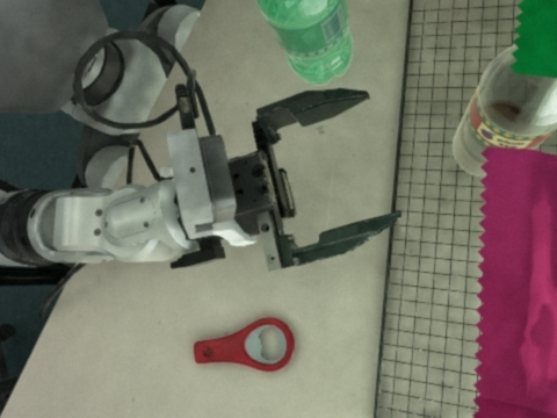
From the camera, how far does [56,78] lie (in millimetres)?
400

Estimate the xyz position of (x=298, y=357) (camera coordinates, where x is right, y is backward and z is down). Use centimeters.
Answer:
(1.9, -33.6, 13.3)

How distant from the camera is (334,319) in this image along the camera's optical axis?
0.331 meters

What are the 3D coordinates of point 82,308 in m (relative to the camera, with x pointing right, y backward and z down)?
(-0.204, -0.407, 0.104)

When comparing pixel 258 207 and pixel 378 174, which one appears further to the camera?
pixel 378 174

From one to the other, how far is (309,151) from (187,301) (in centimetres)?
18.9

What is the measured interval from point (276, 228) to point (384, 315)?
138 mm

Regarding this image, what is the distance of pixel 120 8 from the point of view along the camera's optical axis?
1.489m

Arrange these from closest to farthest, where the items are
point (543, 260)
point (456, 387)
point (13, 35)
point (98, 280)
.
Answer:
point (543, 260), point (456, 387), point (13, 35), point (98, 280)

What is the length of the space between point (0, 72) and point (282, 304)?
0.322 metres

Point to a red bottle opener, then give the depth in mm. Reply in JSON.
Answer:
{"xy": [248, 337], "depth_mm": 347}

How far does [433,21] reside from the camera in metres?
0.342

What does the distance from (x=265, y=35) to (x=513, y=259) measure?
35.7cm

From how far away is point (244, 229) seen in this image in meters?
0.253

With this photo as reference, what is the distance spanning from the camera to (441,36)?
33.8 cm

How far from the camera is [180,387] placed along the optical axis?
36.4 centimetres

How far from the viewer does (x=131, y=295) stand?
0.393 m

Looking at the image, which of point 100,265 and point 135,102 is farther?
point 135,102
